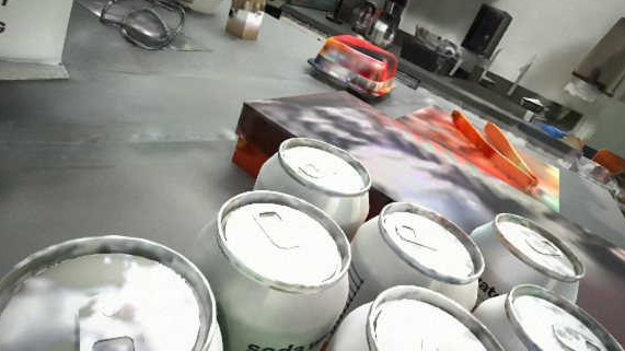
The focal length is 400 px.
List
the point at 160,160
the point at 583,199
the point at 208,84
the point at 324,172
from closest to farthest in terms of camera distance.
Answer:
1. the point at 324,172
2. the point at 160,160
3. the point at 208,84
4. the point at 583,199

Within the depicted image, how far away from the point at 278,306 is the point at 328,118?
32.6cm

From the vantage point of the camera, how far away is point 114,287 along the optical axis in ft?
0.366

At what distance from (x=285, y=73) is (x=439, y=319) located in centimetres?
68.2

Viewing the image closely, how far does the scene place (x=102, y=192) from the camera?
0.316 meters

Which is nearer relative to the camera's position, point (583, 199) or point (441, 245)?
point (441, 245)

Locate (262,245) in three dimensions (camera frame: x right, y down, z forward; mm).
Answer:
(-19, 26, 148)

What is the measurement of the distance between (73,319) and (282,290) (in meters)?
0.060

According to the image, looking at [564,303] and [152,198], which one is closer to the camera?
[564,303]

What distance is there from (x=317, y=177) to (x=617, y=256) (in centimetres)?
37.5

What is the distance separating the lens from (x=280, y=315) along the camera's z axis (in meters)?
0.134

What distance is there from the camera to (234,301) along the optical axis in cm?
13.3

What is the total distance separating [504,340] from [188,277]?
127 millimetres

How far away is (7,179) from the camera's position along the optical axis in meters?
0.293

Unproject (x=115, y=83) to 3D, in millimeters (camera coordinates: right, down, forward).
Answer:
(-237, -111, 484)

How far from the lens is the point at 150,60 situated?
58.5cm

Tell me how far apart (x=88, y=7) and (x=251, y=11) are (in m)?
0.308

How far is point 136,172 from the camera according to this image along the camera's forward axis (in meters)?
0.353

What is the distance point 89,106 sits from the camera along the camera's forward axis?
41.8 centimetres

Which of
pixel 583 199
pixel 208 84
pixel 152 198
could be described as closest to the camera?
pixel 152 198

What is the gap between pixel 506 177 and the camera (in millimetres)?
569

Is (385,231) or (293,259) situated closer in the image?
(293,259)

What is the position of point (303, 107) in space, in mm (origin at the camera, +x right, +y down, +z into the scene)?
(-10, -75, 441)
